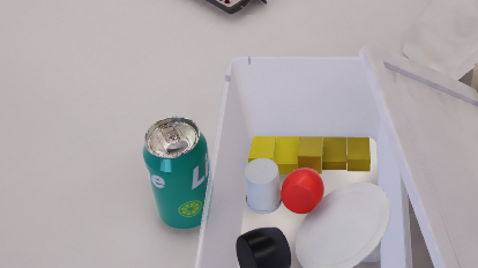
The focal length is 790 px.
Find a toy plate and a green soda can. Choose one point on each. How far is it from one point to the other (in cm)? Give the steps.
Toy plate: pixel (351, 216), depth ≈ 82.2 cm
Green soda can: pixel (174, 150), depth ≈ 77.8 cm
Gap across the image ≈ 18.8 cm
Depth gap = 82.2 − 77.8 = 4.4 cm
Total distance = √(gap across the image² + depth gap²) = √(18.8² + 4.4²) = 19.3 cm
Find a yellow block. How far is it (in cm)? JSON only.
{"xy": [358, 154], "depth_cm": 90.6}
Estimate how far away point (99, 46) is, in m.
1.063
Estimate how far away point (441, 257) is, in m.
0.673
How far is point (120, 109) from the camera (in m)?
0.981
